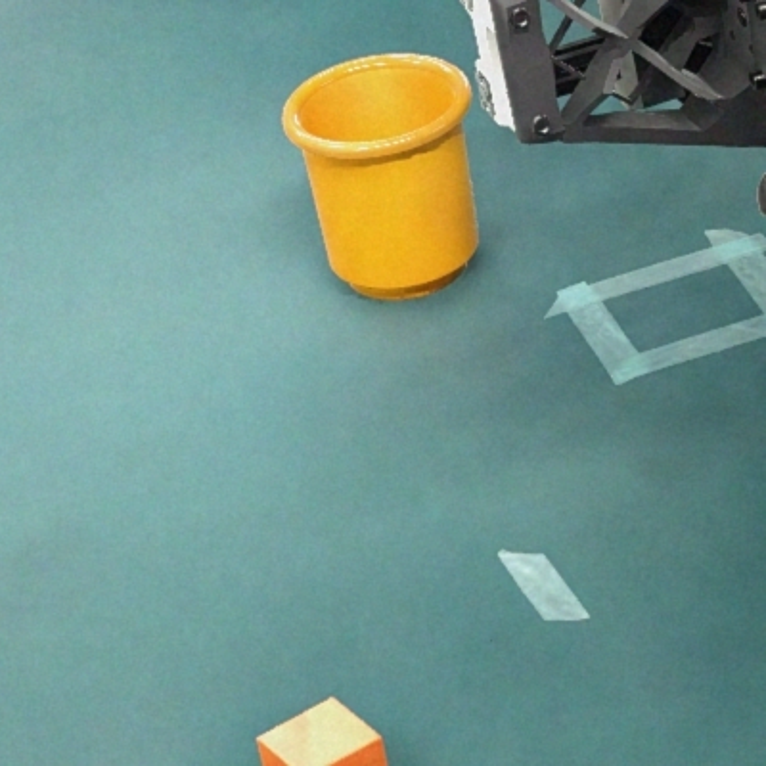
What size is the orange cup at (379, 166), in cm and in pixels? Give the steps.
Physical size ≈ 7.9 cm
Opposite edges: (374, 55), (387, 300)
Size in pixels = √((387 - 374)² + (300 - 55)²) = 245 px
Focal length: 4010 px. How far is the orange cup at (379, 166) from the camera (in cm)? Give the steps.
Depth = focal length · physical size / size in pixels = 4010 · 7.9 / 245 = 129.3 cm
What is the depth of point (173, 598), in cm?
117.5
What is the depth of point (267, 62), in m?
1.443
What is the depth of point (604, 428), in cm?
120.6
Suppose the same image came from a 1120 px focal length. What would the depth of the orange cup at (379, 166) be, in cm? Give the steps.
Depth = focal length · physical size / size in pixels = 1120 · 7.9 / 245 = 36.1 cm
